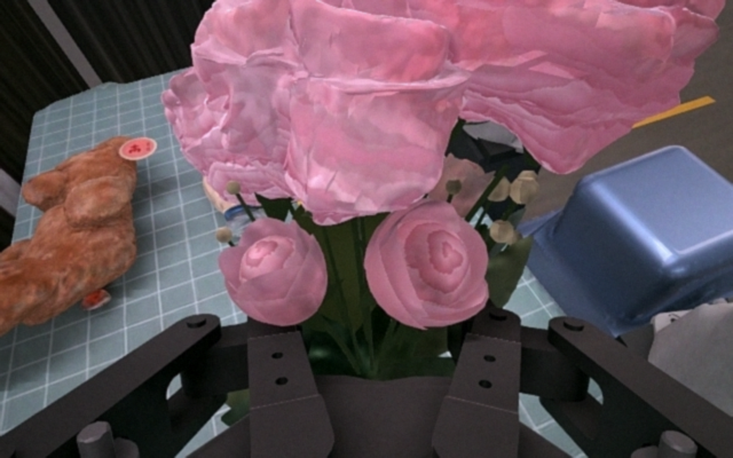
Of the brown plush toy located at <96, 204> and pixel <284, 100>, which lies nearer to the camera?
Pixel <284, 100>

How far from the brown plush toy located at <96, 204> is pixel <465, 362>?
59.1 cm

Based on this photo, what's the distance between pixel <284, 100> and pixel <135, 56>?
165.6 cm

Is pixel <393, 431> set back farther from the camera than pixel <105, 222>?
No

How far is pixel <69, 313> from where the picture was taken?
56.7 cm

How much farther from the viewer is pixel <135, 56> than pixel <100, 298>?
84.6 cm

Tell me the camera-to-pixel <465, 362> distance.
8.2 cm

